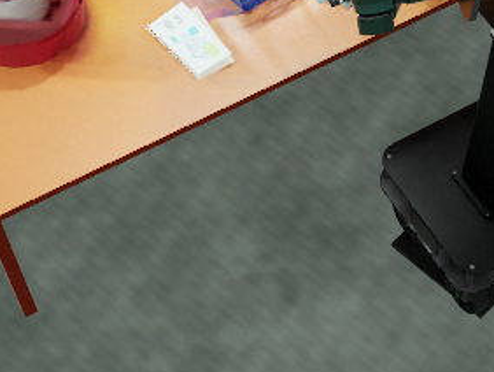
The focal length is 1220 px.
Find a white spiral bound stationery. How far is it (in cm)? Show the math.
Pixel: (197, 39)
Opposite edges: (173, 55), (211, 28)
Size in the image = sqrt((211 - 173)^2 + (55 - 28)^2) = 47 px
Real size ≈ 12.1 cm
Depth = focal length * real size / size in the image = 1220 * 12.1 / 47 = 314.1 cm
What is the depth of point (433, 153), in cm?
343.0
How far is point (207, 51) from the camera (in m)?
3.123
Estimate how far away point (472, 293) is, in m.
3.474
